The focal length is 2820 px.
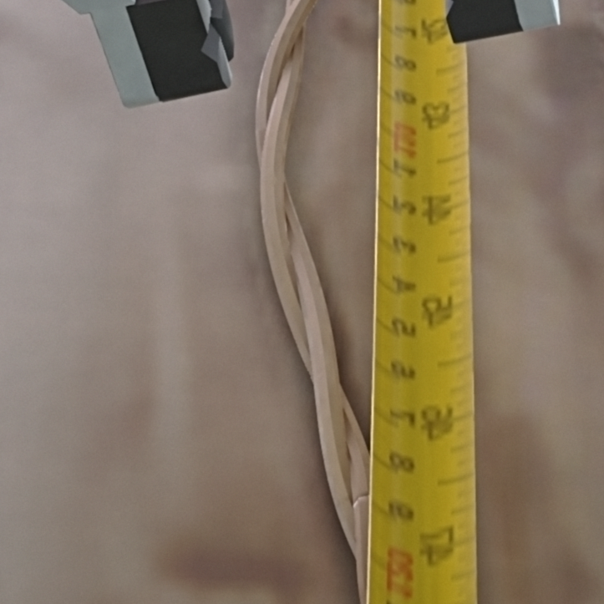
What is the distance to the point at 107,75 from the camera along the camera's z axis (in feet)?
1.713

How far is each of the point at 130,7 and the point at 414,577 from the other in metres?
0.088

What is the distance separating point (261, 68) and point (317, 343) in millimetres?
95

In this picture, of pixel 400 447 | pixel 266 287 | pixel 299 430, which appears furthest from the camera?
pixel 266 287

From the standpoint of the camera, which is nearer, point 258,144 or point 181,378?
point 181,378

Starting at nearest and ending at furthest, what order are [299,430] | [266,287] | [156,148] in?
[299,430] < [266,287] < [156,148]

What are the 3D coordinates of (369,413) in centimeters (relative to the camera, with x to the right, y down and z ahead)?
(1.1, 1.8, 44.7)

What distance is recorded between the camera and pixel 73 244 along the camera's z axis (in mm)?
480

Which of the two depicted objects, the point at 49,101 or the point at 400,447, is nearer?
the point at 400,447

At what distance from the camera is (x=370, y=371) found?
45.6 centimetres

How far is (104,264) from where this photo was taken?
0.476 m

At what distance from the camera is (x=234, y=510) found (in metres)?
0.428

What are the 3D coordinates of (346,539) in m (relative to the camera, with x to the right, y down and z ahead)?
(0.007, 0.036, 0.424)

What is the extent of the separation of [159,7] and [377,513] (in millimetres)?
78

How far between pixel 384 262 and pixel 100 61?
10.8cm

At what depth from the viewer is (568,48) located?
537mm

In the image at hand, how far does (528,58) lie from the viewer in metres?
0.533

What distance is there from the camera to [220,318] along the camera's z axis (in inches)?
18.32

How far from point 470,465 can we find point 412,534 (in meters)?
0.016

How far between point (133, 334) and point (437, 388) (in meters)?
0.063

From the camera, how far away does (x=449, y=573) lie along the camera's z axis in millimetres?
391

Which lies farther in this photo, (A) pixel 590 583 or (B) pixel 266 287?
(B) pixel 266 287

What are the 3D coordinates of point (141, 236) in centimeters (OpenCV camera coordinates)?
(-2.7, -1.1, 48.3)
